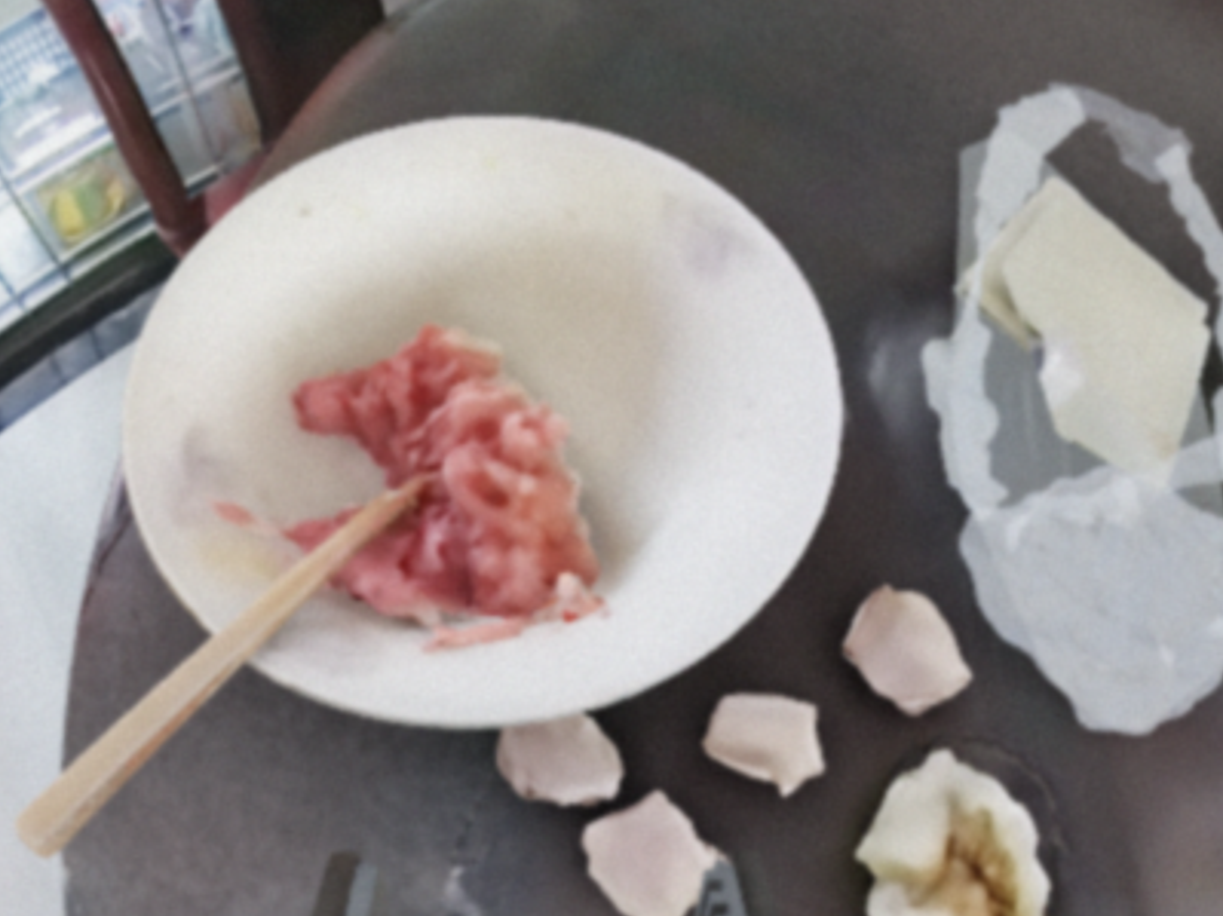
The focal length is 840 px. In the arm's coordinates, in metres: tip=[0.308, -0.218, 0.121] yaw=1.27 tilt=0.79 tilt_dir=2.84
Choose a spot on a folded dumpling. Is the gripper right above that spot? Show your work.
Folded dumpling: at (568, 752)
Spot straight below the gripper: (539, 882)
Error right in the image ≈ 0.008 m
Error up in the image ≈ 0.032 m
Image right, in the arm's axes = (cos(yaw), sin(yaw)) = (cos(1.27), sin(1.27)) = (0.296, 0.955)
Image up, in the arm's axes = (-sin(yaw), cos(yaw)) = (-0.955, 0.296)
Move = error right × image right + error up × image up = 0.008 × (0.296, 0.955) + 0.032 × (-0.955, 0.296) = (-0.028, 0.017) m
Goal = tip + move = (0.308, -0.218) + (-0.028, 0.017) = (0.280, -0.201) m
Distance to move = √((-0.028)² + 0.017²) = 0.033 m
Lined up (within 0.02 m)? 0.033 ≥ 0.02, so no
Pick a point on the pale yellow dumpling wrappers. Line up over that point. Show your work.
Pale yellow dumpling wrappers: at (1101, 350)
Spot straight below the gripper: (539, 882)
Error right in the image ≈ 0.199 m
Error up in the image ≈ 0.160 m
Image right, in the arm's axes = (cos(yaw), sin(yaw)) = (cos(1.27), sin(1.27)) = (0.296, 0.955)
Image up, in the arm's axes = (-sin(yaw), cos(yaw)) = (-0.955, 0.296)
Move = error right × image right + error up × image up = 0.199 × (0.296, 0.955) + 0.160 × (-0.955, 0.296) = (-0.094, 0.237) m
Goal = tip + move = (0.308, -0.218) + (-0.094, 0.237) = (0.214, 0.019) m
Distance to move = √((-0.094)² + 0.237²) = 0.255 m
Already lined up (within 0.02 m)? 0.255 ≥ 0.02, so no
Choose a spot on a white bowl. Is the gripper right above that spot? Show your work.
White bowl: at (541, 225)
Spot straight below the gripper: (539, 882)
Error right in the image ≈ 0.002 m
Error up in the image ≈ 0.184 m
Image right, in the arm's axes = (cos(yaw), sin(yaw)) = (cos(1.27), sin(1.27)) = (0.296, 0.955)
Image up, in the arm's axes = (-sin(yaw), cos(yaw)) = (-0.955, 0.296)
Move = error right × image right + error up × image up = 0.002 × (0.296, 0.955) + 0.184 × (-0.955, 0.296) = (-0.175, 0.056) m
Goal = tip + move = (0.308, -0.218) + (-0.175, 0.056) = (0.133, -0.162) m
Distance to move = √((-0.175)² + 0.056²) = 0.184 m
Lined up (within 0.02 m)? 0.184 ≥ 0.02, so no
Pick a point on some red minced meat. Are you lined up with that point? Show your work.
Red minced meat: at (430, 436)
Spot straight below the gripper: (539, 882)
Error right in the image ≈ -0.028 m
Error up in the image ≈ 0.114 m
Image right, in the arm's axes = (cos(yaw), sin(yaw)) = (cos(1.27), sin(1.27)) = (0.296, 0.955)
Image up, in the arm's axes = (-sin(yaw), cos(yaw)) = (-0.955, 0.296)
Move = error right × image right + error up × image up = -0.028 × (0.296, 0.955) + 0.114 × (-0.955, 0.296) = (-0.117, 0.007) m
Goal = tip + move = (0.308, -0.218) + (-0.117, 0.007) = (0.191, -0.211) m
Distance to move = √((-0.117)² + 0.007²) = 0.117 m
Lined up (within 0.02 m)? 0.117 ≥ 0.02, so no
